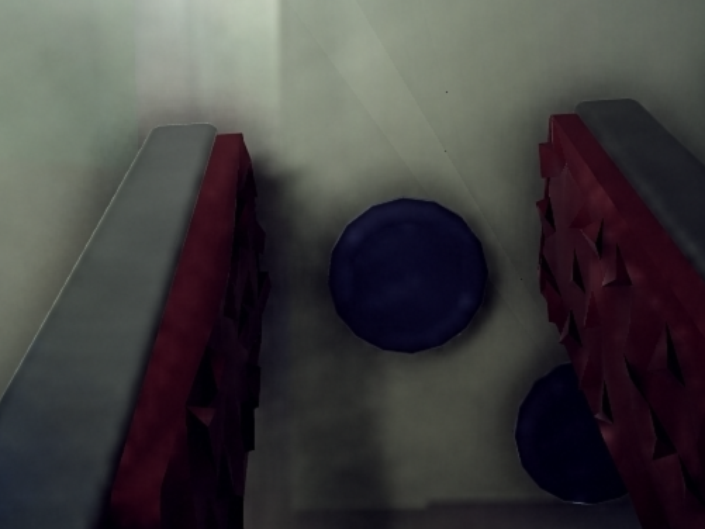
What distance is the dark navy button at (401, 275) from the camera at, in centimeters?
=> About 8 cm
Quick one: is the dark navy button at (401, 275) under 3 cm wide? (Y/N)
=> Y
